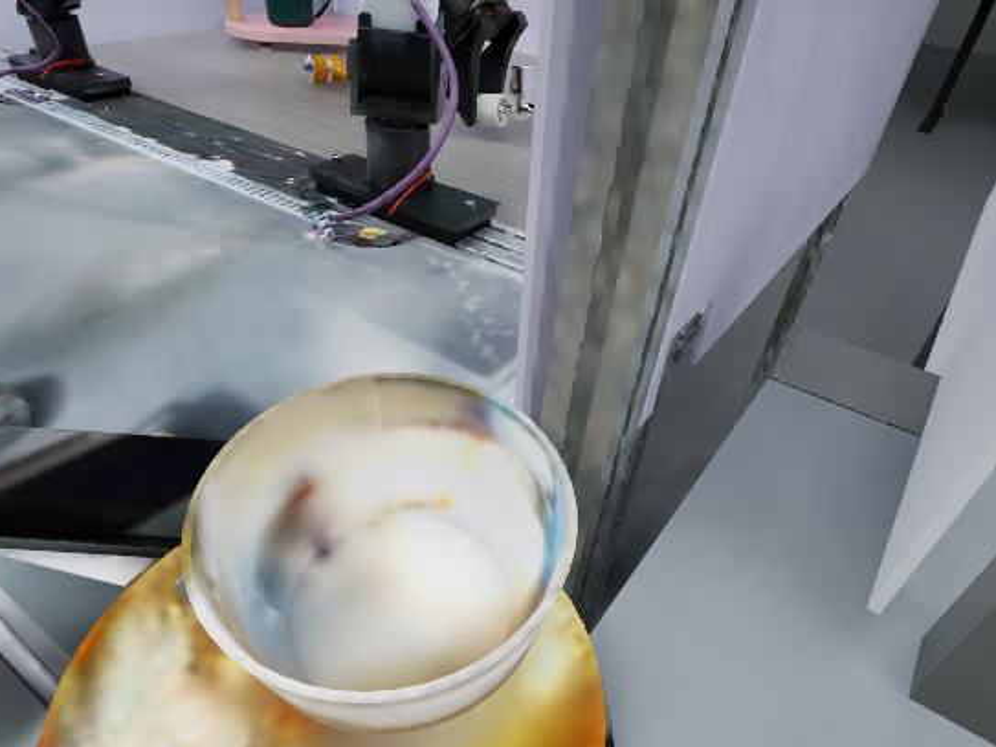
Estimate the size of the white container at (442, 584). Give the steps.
Actual span ~ 13.2 cm
Edges: (271, 688), (492, 394)
Apparent span = sqrt((492 - 271)**2 + (688 - 394)**2) = 368 px
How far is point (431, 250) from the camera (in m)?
0.611
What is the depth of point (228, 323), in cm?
49.7
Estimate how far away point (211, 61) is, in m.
1.093
